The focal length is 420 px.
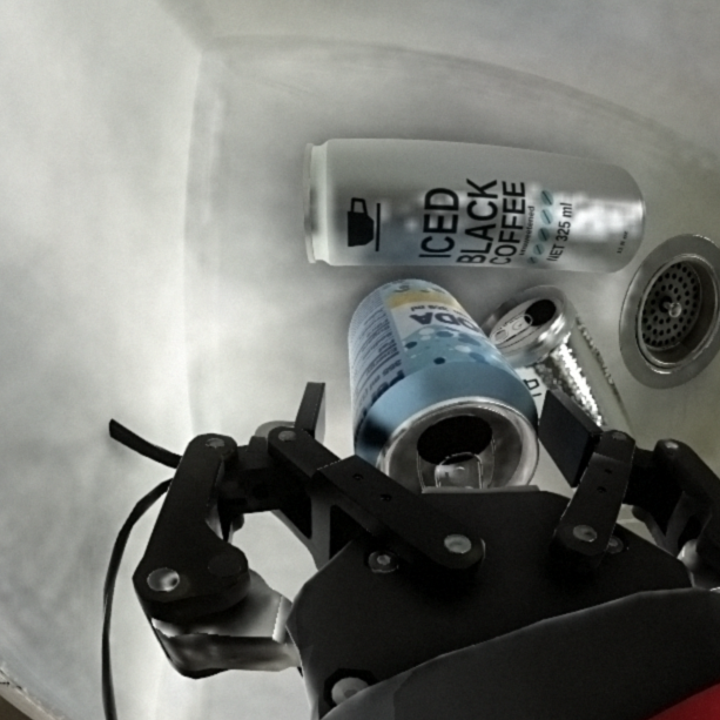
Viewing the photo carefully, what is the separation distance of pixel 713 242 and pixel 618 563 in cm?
27.1

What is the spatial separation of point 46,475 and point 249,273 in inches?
6.13

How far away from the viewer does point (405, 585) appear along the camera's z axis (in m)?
0.067

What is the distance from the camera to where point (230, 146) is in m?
0.189

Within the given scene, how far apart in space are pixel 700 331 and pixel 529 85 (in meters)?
0.230

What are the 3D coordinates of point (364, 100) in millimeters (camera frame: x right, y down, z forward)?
(2, -129, 182)

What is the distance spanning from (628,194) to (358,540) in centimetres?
18.1

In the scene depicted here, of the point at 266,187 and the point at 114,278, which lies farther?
the point at 266,187

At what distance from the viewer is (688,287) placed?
0.249 meters

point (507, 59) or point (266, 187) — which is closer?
point (507, 59)

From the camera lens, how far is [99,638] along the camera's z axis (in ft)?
0.325

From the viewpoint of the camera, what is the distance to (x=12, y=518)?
0.218 feet

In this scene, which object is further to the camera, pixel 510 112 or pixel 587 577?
pixel 510 112

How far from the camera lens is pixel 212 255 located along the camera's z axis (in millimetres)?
212

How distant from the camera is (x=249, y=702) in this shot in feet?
0.532

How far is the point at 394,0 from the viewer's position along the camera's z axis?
0.112 meters

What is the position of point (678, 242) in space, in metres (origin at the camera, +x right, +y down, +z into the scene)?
(0.210, -0.078, 0.214)

